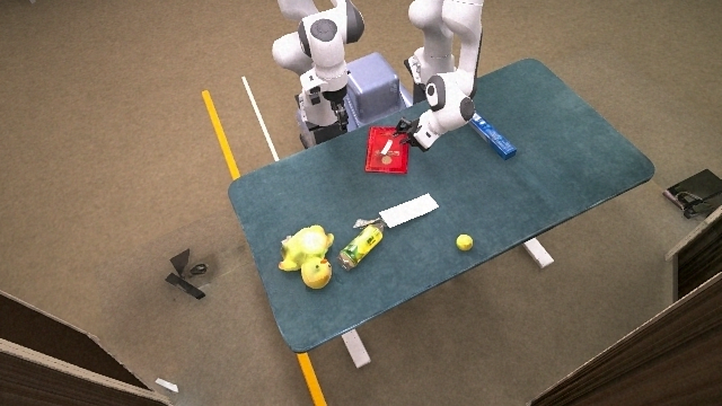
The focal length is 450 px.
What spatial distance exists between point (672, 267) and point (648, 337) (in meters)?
1.513

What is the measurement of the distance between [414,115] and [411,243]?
572 millimetres

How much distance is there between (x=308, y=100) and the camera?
1720 millimetres

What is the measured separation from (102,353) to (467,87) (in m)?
1.834

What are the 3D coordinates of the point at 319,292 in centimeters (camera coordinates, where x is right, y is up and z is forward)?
(-13.1, -28.6, 142.9)

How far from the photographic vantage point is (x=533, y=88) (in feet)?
5.981

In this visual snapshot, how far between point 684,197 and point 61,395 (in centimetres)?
265.5

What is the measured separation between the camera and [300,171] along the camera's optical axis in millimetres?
1692

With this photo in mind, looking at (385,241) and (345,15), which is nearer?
(345,15)

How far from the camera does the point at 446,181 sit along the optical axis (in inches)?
63.66

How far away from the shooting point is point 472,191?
1585 mm

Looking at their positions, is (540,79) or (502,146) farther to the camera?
(540,79)

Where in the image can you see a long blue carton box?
(500, 144)

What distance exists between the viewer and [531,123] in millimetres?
1726

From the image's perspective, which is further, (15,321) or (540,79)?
(540,79)

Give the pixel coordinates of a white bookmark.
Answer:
(423, 203)

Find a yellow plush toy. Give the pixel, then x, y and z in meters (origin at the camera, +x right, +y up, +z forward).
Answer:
(314, 239), at (-0.149, -0.116, 1.423)

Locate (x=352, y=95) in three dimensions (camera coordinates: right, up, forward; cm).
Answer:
(-3.6, 46.1, 191.7)

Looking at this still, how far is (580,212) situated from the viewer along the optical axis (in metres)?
1.512

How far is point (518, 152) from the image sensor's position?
5.438 feet
